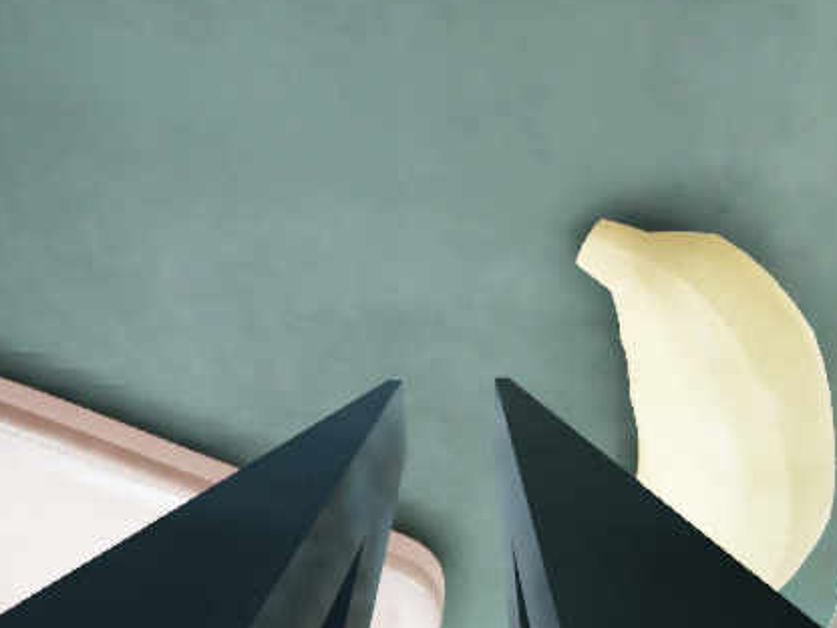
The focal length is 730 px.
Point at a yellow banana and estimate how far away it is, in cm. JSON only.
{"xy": [689, 312], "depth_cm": 12.7}
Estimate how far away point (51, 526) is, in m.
0.170
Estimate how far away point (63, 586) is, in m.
0.046
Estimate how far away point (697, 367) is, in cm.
12.7
